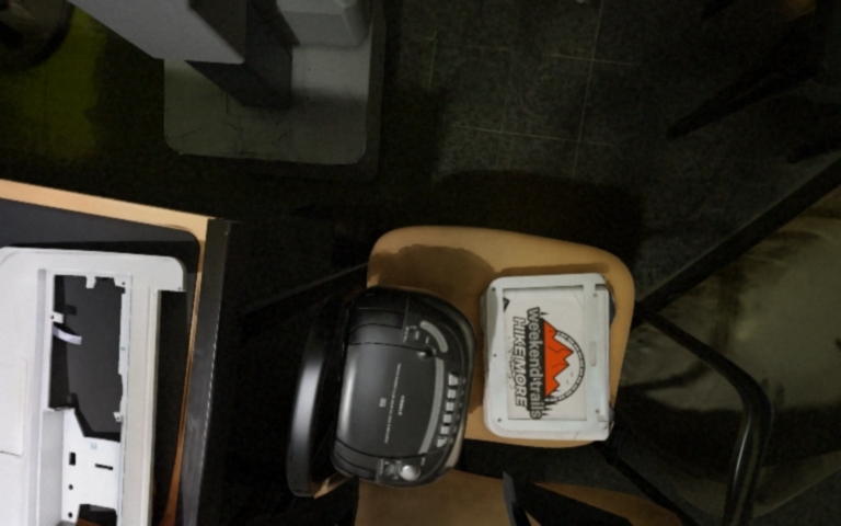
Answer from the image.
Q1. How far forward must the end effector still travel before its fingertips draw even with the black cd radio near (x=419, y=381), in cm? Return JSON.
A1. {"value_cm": 20}

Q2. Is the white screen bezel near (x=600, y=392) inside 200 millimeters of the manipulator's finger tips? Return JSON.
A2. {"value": false}

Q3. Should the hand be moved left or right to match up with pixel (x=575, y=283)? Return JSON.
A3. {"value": "right"}

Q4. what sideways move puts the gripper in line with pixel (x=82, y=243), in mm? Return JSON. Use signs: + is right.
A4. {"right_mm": -291}

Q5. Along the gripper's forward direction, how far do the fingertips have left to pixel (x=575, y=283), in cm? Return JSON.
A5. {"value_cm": 29}

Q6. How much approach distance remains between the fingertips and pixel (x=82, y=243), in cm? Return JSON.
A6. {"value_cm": 7}

